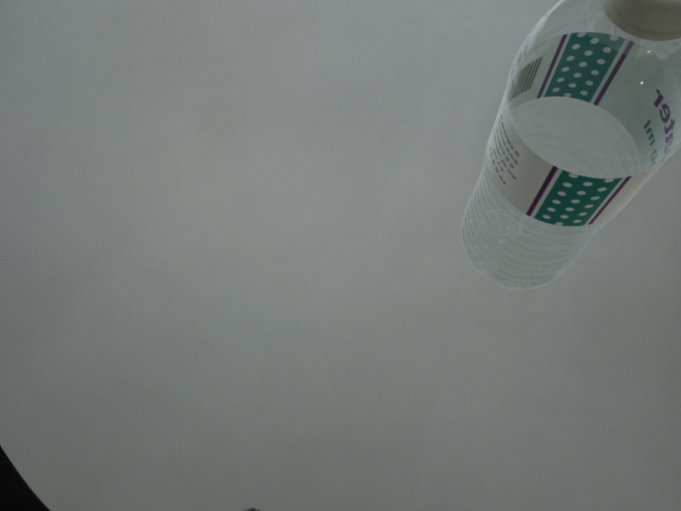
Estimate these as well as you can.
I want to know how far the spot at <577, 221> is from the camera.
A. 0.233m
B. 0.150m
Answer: A
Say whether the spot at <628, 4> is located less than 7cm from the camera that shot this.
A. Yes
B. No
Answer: B
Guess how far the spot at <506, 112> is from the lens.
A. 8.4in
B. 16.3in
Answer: A
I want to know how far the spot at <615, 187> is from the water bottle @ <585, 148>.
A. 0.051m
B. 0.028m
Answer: B
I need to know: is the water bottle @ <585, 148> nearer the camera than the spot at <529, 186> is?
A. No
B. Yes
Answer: B
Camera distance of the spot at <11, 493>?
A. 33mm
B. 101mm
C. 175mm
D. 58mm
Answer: D
